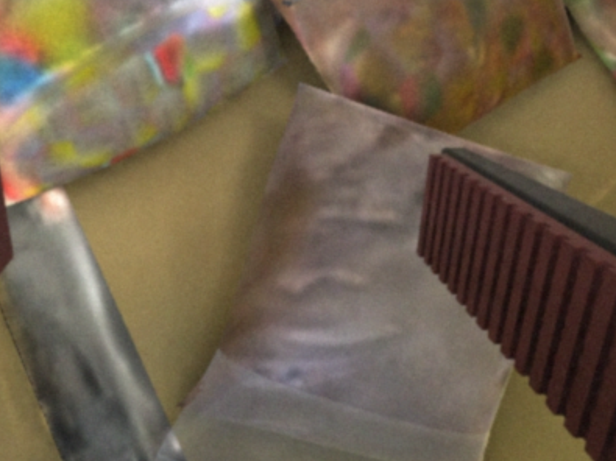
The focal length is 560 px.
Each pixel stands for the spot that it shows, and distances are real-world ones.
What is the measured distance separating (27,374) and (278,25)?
0.197 metres

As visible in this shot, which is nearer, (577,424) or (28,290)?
(577,424)

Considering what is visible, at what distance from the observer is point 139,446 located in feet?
0.750

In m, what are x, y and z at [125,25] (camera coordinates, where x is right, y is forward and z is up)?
(-0.071, 0.212, 0.080)

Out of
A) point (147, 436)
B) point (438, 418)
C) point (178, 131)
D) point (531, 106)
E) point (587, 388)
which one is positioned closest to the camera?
point (587, 388)

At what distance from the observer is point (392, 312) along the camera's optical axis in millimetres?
193

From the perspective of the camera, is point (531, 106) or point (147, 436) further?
point (531, 106)

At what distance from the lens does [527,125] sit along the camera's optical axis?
27.1 centimetres

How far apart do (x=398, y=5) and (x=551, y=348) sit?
0.181 meters

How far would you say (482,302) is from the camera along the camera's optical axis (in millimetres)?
93

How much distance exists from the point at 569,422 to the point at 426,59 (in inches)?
7.19

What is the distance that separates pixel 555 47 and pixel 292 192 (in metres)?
0.143

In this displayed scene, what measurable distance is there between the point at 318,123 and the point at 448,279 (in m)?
0.113

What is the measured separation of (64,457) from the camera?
0.225 metres

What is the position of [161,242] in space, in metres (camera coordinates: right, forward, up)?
(-0.065, 0.241, -0.005)

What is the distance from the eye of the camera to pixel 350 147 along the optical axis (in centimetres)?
20.0

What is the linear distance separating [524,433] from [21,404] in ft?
0.705

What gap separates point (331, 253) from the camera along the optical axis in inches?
7.69

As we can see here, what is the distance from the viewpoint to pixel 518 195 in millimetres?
88

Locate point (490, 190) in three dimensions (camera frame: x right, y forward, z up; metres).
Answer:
(0.028, 0.091, 0.006)

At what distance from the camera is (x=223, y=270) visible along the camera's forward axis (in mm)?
242

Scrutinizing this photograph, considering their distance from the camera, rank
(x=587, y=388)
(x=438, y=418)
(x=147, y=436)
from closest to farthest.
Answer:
1. (x=587, y=388)
2. (x=438, y=418)
3. (x=147, y=436)

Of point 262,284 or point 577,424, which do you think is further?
point 262,284
